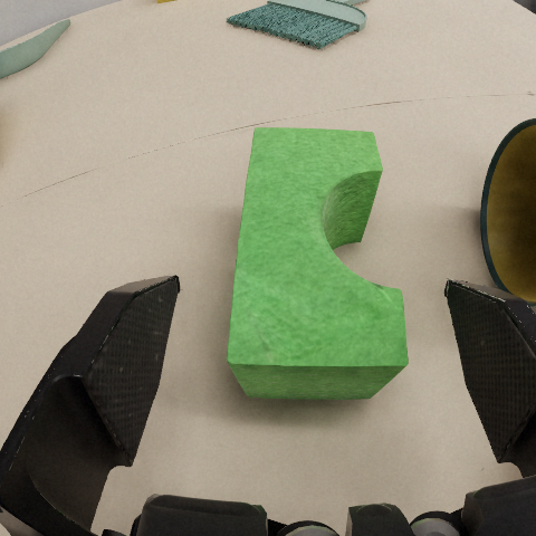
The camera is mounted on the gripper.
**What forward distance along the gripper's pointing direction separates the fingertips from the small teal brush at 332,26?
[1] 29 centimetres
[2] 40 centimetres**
1

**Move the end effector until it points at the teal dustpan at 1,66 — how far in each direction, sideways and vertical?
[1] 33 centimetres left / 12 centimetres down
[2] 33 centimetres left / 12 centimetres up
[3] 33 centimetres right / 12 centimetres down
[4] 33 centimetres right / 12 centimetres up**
2

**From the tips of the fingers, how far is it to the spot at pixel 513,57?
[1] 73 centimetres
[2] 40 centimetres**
2

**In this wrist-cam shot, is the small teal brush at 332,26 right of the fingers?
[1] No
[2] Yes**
2

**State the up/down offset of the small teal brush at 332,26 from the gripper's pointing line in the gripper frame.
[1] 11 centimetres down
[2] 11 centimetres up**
2

